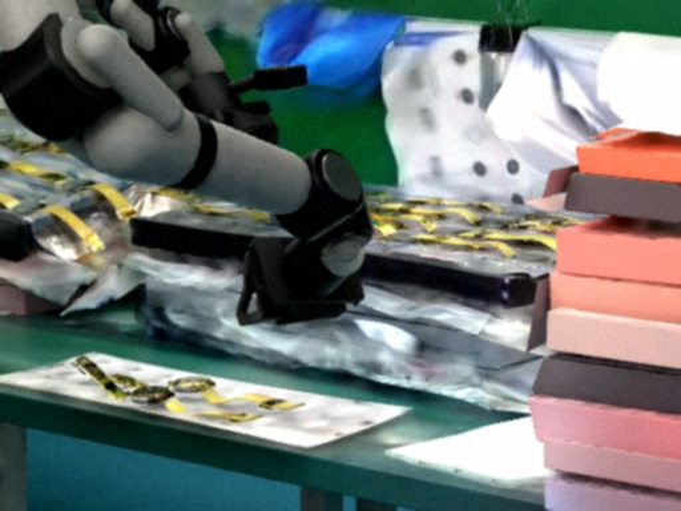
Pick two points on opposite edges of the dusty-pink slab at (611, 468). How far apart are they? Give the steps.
Physical size: about 2.7 cm
Opposite edges: (609, 480), (615, 448)
Apparent size = sqrt((615 - 609)^2 + (480 - 448)^2) = 33 px
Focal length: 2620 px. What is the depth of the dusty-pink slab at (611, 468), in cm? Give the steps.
Depth = focal length * physical size / apparent size = 2620 * 2.7 / 33 = 214.4 cm
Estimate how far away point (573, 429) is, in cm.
213.1
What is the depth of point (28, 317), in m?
2.906
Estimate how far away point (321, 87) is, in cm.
308.7
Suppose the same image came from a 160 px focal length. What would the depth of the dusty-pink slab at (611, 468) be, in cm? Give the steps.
Depth = focal length * physical size / apparent size = 160 * 2.7 / 33 = 13.1 cm
